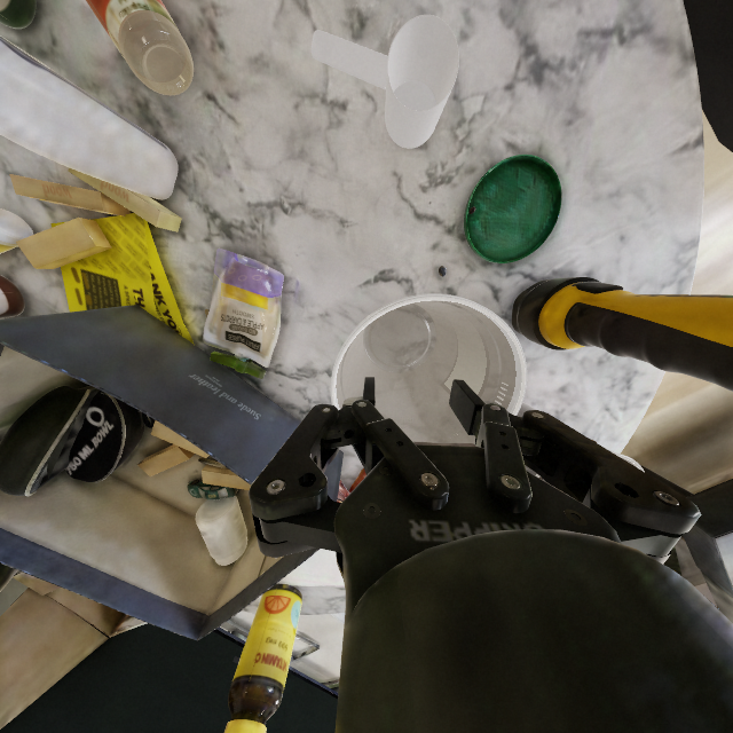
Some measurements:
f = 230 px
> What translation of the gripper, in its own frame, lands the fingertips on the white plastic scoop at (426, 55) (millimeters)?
right by 8 mm, up by 229 mm and forward by 79 mm
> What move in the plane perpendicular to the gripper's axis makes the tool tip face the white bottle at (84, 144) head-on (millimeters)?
left by 210 mm and up by 155 mm
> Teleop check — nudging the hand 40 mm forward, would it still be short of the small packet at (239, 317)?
yes
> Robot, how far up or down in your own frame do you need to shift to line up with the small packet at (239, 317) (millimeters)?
up by 41 mm
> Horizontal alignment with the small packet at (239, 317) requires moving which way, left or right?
left
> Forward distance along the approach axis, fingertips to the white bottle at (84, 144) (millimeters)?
22 mm
